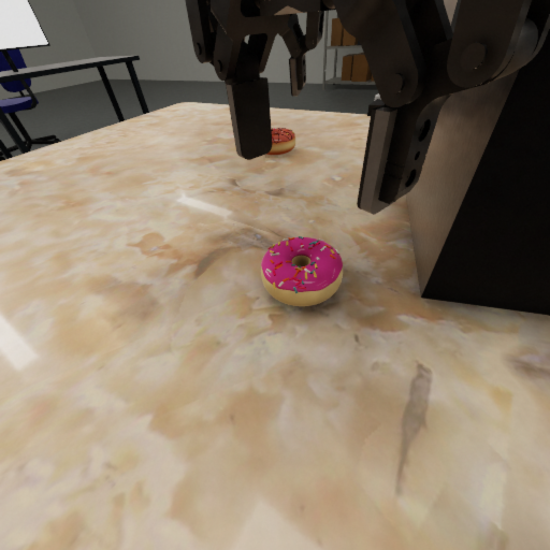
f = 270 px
Are the camera and the pink mini donut @ [316, 278] separated by more than 8 cm? Reply YES or NO.
YES
Are the camera and the surface at [496, 393] separated by more than 23 cm? Reply YES or NO.
NO
Are the camera and the surface at [129, 360] separated by more than 7.3 cm? Reply YES or NO.
YES
Are the camera and the surface at [307, 251] separated by more than 40 cm? Reply YES or NO.
NO
Are the camera and the surface at [463, 223] separated by more than 8 cm? Reply YES or NO.
YES
Are the camera and the surface at [533, 37] separated by more than 11 cm? Reply YES or NO.
NO
Of the surface at [299, 302] and the surface at [473, 546], which lies nearer to the camera? Use a full sentence.
Of the surface at [473, 546] and the surface at [299, 302], the one nearer the lens is the surface at [473, 546].
